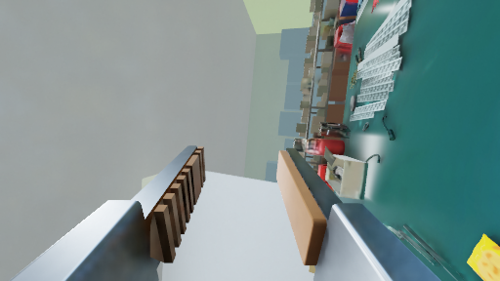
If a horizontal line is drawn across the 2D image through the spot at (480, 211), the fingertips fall above it.
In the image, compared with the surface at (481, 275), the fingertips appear higher.
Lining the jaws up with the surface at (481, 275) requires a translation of 11.1 inches to the right and 7.3 inches down.
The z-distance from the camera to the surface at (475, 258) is 8.2 inches.
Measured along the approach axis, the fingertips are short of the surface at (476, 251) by 3.0 inches.
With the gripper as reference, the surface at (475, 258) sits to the right.
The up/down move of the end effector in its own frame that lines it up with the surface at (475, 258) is 6.9 inches down.
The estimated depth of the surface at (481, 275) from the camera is 7.8 inches.
